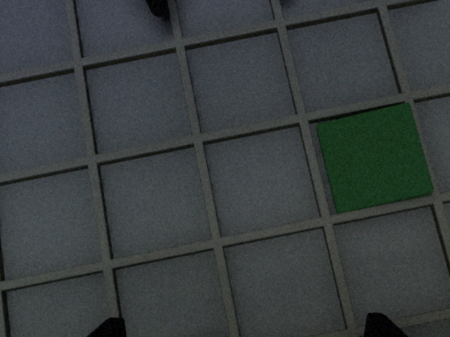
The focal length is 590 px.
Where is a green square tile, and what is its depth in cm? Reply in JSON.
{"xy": [380, 143], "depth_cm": 15.9}
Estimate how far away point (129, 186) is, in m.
0.164
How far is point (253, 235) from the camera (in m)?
0.157
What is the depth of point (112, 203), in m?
0.163
